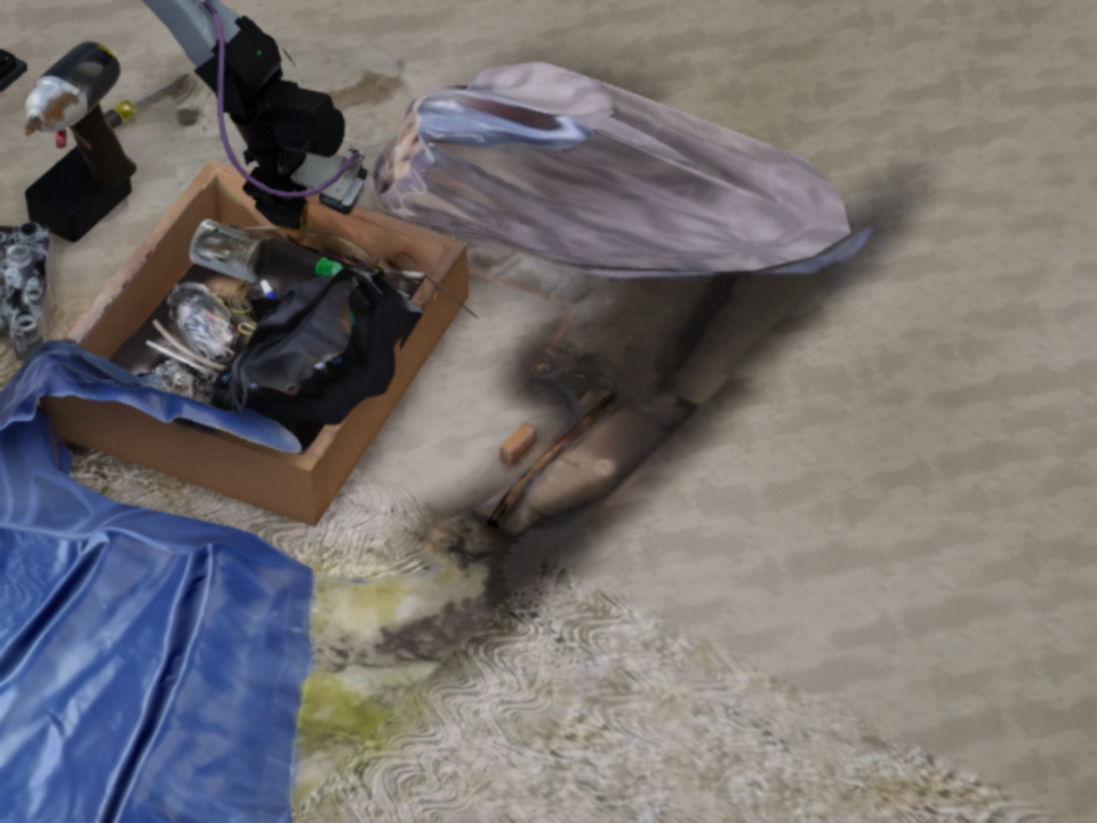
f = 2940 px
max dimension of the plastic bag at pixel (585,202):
0.57 metres
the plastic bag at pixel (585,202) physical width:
0.22 metres
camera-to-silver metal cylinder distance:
3.53 metres
